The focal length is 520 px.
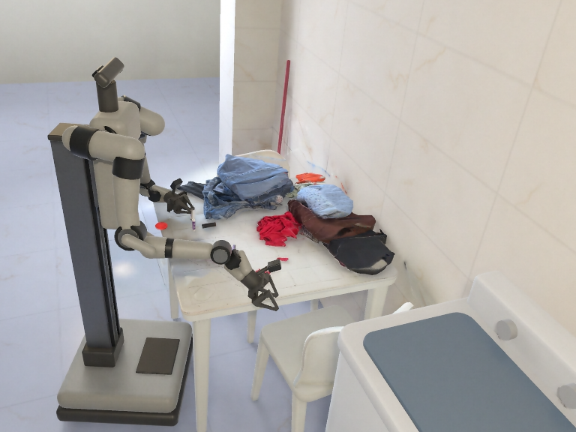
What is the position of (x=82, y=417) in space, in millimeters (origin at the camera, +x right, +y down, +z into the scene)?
(-823, 808, 2085)

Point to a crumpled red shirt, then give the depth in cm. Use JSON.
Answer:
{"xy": [282, 226], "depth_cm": 216.5}

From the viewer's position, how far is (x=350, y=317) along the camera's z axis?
2.188 metres

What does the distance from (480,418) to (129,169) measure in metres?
1.106

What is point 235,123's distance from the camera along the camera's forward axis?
3280 millimetres

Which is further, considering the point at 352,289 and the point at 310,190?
the point at 310,190

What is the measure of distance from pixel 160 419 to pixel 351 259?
3.299 feet

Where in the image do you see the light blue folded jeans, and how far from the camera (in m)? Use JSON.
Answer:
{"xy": [242, 175], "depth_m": 2.294}

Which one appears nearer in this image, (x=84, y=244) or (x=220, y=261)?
(x=220, y=261)

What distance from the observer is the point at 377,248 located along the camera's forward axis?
6.617 ft

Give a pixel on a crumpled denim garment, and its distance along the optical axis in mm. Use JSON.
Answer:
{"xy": [220, 199], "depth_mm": 2259}

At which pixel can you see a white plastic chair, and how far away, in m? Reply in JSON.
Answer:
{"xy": [297, 357], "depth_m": 1.979}

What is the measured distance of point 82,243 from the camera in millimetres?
1869

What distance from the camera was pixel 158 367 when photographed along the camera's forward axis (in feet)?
7.169

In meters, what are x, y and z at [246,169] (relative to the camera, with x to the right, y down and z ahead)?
(-0.188, -0.208, 2.343)

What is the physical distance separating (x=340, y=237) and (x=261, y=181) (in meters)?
0.458

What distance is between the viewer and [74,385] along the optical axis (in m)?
2.085

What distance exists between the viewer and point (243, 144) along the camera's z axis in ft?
11.062

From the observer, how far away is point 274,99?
3258mm

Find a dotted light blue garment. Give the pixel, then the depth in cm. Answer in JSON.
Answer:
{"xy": [331, 196], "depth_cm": 219.3}

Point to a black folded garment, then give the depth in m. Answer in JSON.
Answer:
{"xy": [370, 253], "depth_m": 2.004}

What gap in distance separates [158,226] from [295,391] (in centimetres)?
85.8

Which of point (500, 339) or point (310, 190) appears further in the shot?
point (310, 190)
